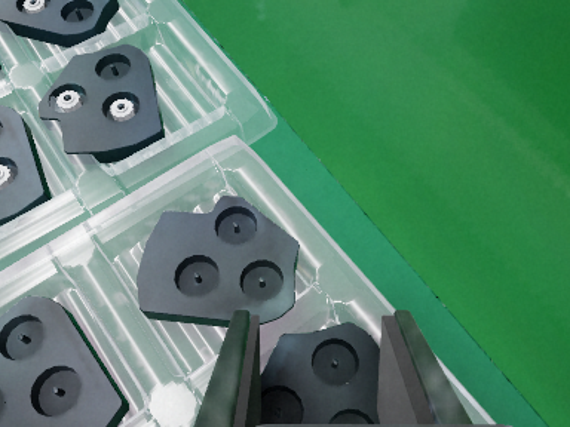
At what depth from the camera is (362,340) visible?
15.2 cm

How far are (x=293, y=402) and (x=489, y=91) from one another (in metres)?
0.140

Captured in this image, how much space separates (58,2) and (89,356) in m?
0.145

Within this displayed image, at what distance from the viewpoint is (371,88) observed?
212 millimetres

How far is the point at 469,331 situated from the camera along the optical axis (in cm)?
16.6

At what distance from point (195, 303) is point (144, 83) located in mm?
86

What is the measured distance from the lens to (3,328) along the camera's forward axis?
156 mm

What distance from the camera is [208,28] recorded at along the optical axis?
22.8 cm

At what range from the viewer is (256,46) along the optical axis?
0.223 m

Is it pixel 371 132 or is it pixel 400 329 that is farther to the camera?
pixel 371 132

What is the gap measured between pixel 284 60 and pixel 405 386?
150 millimetres

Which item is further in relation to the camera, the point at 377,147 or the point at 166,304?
the point at 377,147

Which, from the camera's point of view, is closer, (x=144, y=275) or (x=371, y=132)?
(x=144, y=275)

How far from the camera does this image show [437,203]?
18.7cm

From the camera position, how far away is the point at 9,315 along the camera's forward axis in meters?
0.158

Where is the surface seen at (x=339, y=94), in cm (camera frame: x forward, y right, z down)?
(21.1, 2.1, -4.6)

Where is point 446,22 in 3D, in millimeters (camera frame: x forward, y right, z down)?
(228, 68, -80)

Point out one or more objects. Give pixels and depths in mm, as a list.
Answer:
- black block (217, 283): 161 mm
